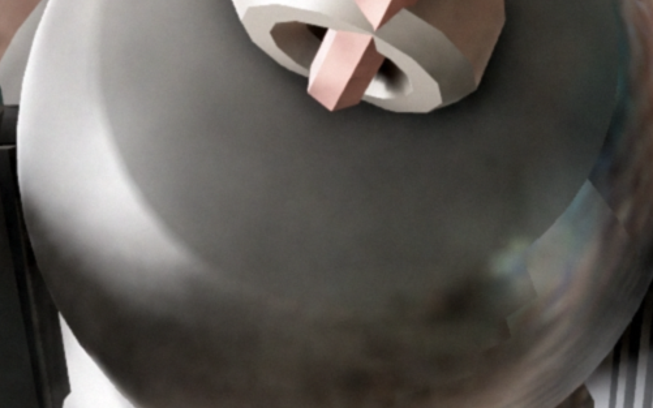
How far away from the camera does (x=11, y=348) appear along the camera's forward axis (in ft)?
0.213

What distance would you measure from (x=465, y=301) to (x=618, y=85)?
11 millimetres

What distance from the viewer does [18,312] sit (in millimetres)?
66

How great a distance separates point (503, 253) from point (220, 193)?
0.48 inches

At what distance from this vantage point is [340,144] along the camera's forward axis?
47 mm

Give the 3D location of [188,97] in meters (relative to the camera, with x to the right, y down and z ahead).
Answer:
(-0.006, -0.004, 0.047)

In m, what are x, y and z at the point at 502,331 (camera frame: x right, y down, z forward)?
(0.008, 0.006, 0.050)

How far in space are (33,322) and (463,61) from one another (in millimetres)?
38

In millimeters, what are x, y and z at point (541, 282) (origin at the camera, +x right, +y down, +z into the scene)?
(9, 3, 49)

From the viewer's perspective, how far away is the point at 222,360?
5.0cm

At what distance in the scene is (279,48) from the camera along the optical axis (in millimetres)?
45

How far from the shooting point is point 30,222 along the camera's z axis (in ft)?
0.193

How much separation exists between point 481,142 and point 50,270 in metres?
0.024

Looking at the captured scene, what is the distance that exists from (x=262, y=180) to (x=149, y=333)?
10 mm

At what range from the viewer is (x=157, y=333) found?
51mm

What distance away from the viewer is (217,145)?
0.047 metres

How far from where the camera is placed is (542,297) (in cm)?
5.0

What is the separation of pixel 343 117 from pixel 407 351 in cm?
1.0
